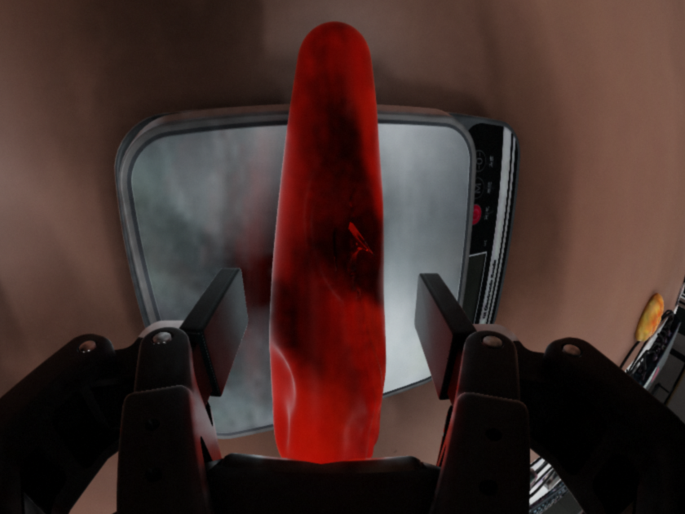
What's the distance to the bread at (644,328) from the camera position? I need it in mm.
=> about 428mm
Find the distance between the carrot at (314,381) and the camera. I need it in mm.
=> about 96mm
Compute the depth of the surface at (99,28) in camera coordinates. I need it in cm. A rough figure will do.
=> about 9cm
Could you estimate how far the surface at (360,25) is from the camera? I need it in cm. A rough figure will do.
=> about 14cm
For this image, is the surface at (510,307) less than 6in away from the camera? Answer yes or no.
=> no
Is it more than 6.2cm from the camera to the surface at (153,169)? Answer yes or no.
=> yes
